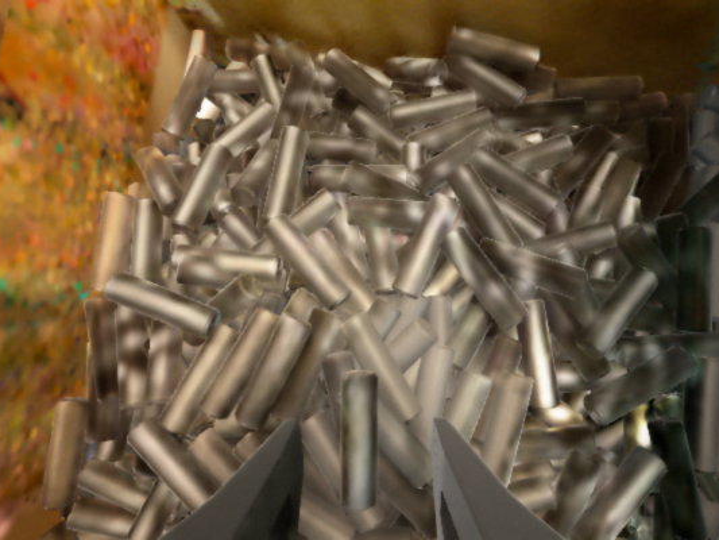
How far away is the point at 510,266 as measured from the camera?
0.14 metres

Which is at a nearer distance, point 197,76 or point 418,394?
point 418,394

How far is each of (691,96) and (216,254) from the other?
192 mm

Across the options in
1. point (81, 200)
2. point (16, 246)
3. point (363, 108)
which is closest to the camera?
point (16, 246)

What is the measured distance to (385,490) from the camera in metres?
0.12

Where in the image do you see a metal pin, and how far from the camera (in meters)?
[151, 305], 0.139 meters

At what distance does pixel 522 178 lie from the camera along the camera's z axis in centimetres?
15.4

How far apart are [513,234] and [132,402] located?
0.421 ft

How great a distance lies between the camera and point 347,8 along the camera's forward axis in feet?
0.55

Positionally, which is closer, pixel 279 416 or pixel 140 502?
pixel 279 416

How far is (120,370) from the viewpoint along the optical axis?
14.9cm

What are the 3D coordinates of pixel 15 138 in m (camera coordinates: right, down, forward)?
(-0.088, -0.034, 0.124)

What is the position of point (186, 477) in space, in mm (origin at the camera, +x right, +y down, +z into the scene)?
(-49, 59, 135)

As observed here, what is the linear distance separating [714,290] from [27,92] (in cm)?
21.1

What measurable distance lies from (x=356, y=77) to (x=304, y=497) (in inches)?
5.71

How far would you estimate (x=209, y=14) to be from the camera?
0.18 m

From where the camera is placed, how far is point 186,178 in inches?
6.72

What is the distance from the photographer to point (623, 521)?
12.4 centimetres
